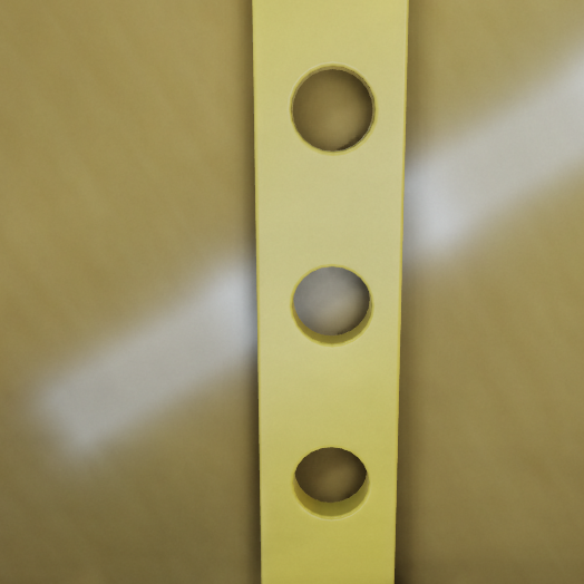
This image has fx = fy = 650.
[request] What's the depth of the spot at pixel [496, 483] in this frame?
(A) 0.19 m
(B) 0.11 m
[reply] (B)
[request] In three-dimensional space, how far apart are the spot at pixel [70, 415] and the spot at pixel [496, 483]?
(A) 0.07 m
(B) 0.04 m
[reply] (A)
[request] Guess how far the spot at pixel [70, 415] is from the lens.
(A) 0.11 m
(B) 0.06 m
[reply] (A)
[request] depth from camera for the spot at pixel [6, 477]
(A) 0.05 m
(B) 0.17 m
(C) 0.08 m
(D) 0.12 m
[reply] (D)
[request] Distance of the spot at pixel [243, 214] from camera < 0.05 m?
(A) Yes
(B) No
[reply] (B)
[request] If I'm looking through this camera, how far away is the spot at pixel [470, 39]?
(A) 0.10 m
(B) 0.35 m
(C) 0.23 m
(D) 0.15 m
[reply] (A)
